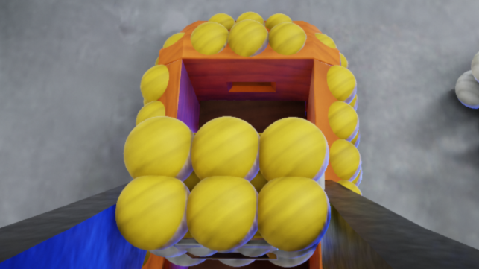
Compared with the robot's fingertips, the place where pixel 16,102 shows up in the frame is higher.
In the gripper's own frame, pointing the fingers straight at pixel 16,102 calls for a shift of 95 mm left and 14 mm down.
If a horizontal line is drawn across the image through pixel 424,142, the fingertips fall below it.
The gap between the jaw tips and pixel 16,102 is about 131 mm.
